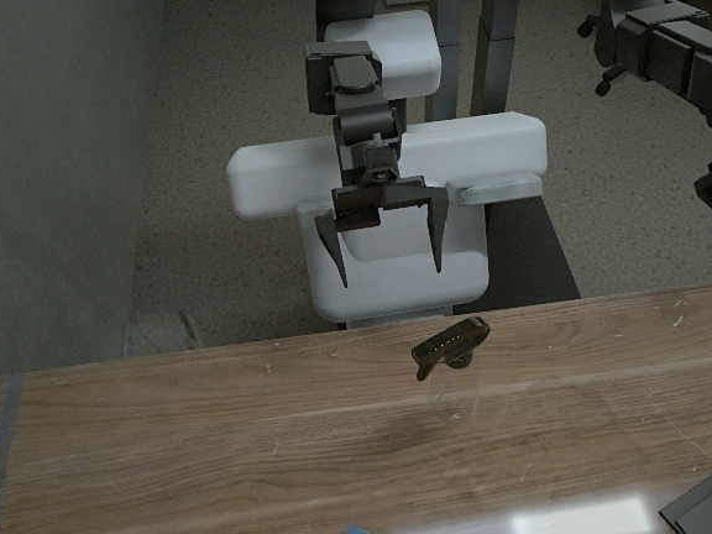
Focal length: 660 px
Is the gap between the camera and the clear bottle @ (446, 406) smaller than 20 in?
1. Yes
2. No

2

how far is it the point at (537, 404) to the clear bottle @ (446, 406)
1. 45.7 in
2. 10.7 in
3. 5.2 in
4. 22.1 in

3

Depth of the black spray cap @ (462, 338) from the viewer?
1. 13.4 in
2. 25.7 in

2

